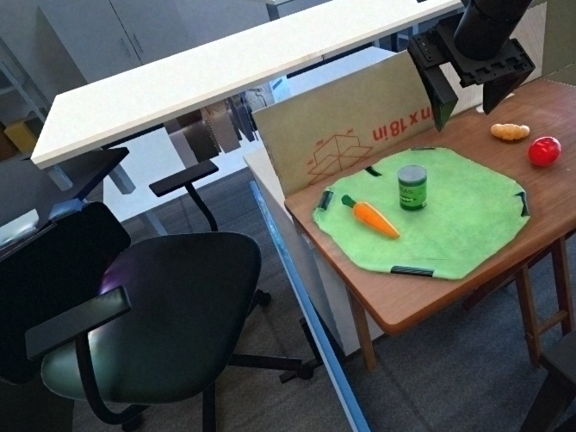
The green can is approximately 4.2cm in width.
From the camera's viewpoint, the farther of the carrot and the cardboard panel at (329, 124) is the cardboard panel.
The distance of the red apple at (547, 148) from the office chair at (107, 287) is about 107.4cm.
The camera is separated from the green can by 51.7cm.
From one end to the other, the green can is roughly 7.3cm.
